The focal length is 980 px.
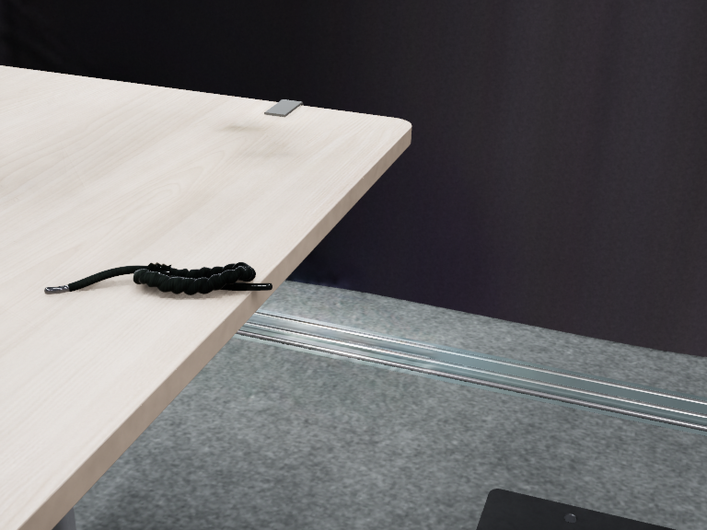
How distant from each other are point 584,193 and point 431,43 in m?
0.378

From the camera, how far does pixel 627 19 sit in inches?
63.62

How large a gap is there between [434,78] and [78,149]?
1.098 meters

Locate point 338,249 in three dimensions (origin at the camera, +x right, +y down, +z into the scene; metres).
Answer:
(-0.030, -0.030, 1.915)

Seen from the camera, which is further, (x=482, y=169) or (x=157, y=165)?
(x=482, y=169)

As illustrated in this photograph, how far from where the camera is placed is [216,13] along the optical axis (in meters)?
1.849

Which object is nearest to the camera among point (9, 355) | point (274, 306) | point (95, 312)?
point (9, 355)

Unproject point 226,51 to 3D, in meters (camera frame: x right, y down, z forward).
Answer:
(-0.242, -0.406, 1.865)

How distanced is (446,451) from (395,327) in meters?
0.380

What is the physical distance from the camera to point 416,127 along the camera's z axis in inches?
71.04

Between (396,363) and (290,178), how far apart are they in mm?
988

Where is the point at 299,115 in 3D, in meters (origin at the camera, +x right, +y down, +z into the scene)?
(-0.046, -0.129, 0.848)

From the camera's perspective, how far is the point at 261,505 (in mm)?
1341

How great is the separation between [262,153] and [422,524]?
2.384 ft

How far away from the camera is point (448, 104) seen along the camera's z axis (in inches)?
69.54

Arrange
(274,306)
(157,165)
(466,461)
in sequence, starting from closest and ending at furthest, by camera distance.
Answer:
(157,165) → (466,461) → (274,306)

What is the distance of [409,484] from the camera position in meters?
1.393

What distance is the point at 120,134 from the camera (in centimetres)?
78.5

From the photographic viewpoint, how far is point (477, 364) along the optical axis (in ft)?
5.430

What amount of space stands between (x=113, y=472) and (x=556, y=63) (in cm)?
98.2

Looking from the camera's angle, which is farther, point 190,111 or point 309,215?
point 190,111

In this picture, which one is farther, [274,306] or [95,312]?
[274,306]

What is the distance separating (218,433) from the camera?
148.7 centimetres
